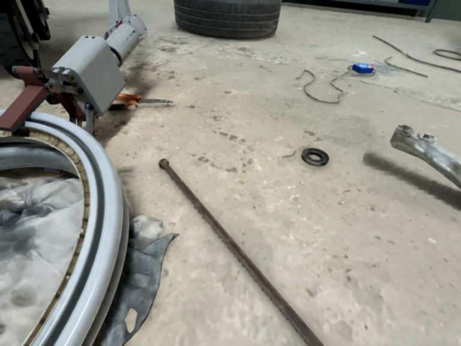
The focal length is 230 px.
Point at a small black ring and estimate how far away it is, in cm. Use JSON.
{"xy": [306, 152], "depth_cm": 42.8}
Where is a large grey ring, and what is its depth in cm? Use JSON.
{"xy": [86, 266], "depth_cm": 16.8}
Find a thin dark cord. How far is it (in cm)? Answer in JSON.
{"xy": [407, 55], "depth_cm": 103.5}
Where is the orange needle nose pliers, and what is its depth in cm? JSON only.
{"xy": [141, 102], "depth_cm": 52.1}
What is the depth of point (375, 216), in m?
0.327
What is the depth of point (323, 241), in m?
0.291
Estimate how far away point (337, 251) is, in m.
0.281
